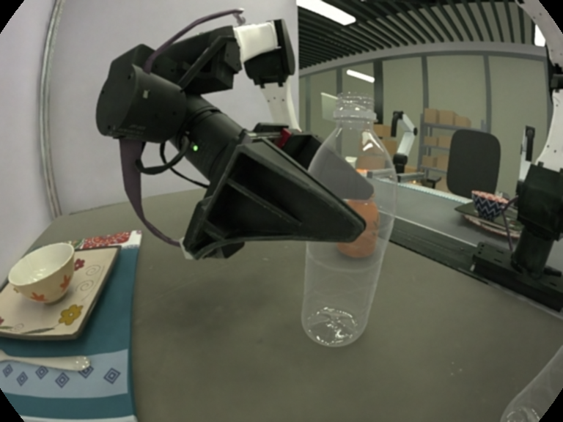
extra depth of point (160, 308) over point (136, 52) = 11.1 centimeters
the white bowl at (53, 268) distance from lens = 20.6 centimeters
direct distance the white bowl at (53, 268)–point (408, 328) = 46.5 centimeters
